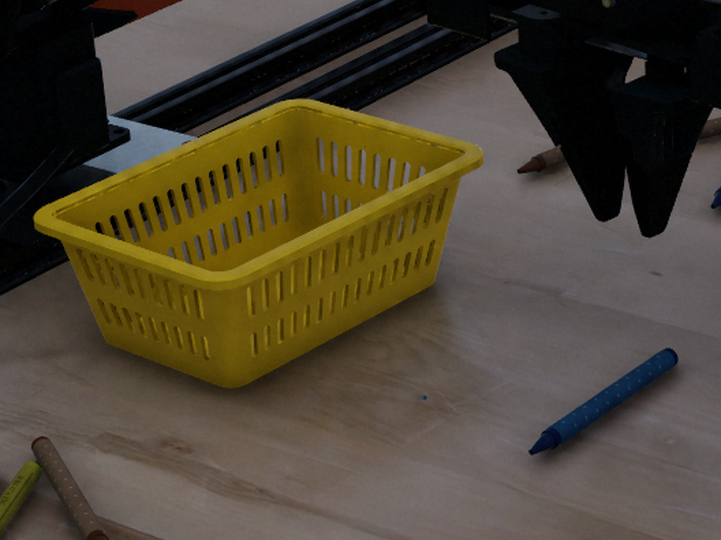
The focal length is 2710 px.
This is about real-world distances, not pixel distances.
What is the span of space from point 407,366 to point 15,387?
0.155 meters

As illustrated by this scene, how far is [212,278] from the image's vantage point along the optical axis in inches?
39.96

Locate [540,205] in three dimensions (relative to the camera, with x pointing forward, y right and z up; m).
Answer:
(1.204, 0.080, 0.029)

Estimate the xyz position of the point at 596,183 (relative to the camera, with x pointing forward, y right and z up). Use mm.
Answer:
(1062, 92, 34)

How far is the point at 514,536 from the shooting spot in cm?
94.4

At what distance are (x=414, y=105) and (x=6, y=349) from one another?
0.986 feet

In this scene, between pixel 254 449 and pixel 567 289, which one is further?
pixel 567 289

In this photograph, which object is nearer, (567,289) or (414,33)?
(567,289)

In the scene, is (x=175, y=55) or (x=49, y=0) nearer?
(x=49, y=0)

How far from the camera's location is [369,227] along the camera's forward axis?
3.539ft

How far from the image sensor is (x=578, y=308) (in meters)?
1.106

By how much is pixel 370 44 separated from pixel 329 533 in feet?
1.645

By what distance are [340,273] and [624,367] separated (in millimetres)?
118

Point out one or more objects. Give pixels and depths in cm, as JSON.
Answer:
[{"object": "yellow basket", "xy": [197, 307], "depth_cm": 104.2}]

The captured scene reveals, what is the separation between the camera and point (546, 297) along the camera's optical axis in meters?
1.117

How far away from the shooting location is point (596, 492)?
96.8cm

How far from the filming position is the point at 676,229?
1171mm

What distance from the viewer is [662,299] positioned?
110.9cm
